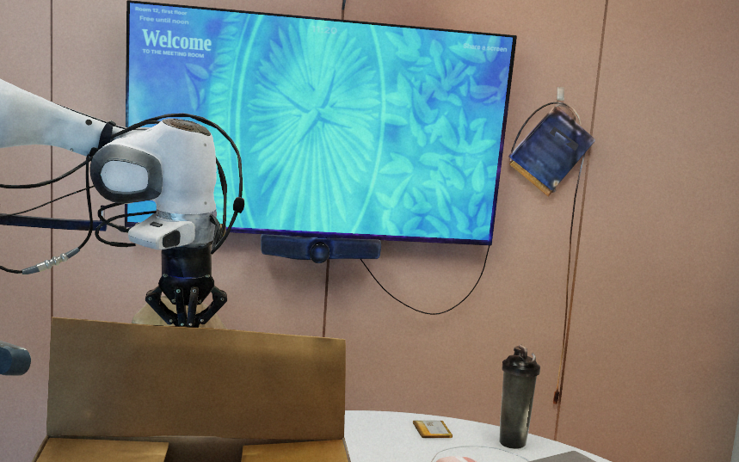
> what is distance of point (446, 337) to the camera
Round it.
approx. 3.1 m
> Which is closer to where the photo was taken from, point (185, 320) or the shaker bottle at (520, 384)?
point (185, 320)
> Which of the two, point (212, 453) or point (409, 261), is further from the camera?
point (409, 261)
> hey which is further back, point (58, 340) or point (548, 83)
point (548, 83)
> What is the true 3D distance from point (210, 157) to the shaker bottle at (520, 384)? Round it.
approx. 1.0 m
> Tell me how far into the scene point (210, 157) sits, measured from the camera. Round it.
approx. 1.3 m
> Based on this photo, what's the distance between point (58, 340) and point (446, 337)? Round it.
approx. 1.9 m
